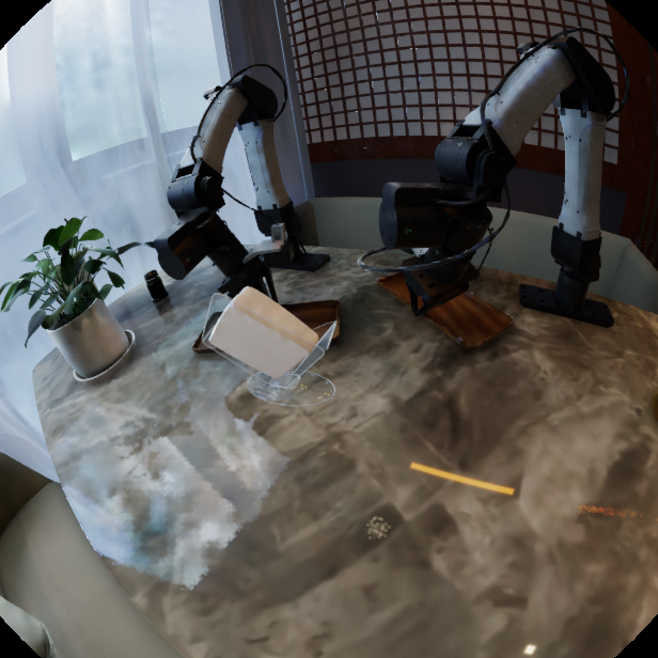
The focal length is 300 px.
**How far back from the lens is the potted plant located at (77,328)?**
That's 38.3 centimeters.

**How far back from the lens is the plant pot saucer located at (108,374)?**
That's 43.6 centimeters.

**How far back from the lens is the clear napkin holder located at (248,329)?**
That's 27.8 centimeters.

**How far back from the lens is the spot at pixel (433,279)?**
That's 37.0 centimeters.

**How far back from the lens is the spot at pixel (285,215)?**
That's 60.9 centimeters.

